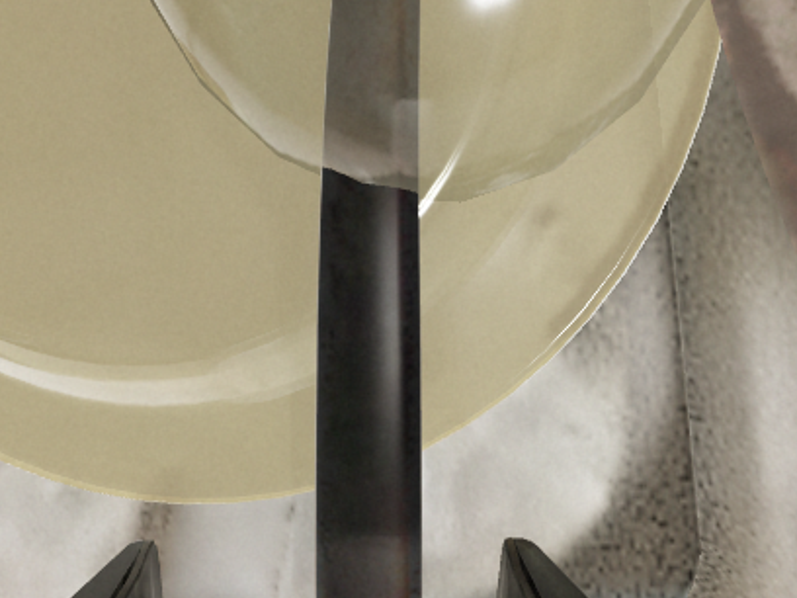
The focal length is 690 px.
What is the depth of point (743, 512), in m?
0.15
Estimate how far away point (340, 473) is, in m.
0.12
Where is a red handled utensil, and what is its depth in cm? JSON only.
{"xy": [778, 67], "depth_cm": 11.8}
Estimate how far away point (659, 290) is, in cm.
14.8
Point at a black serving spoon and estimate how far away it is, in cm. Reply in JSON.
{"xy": [364, 469], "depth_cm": 12.3}
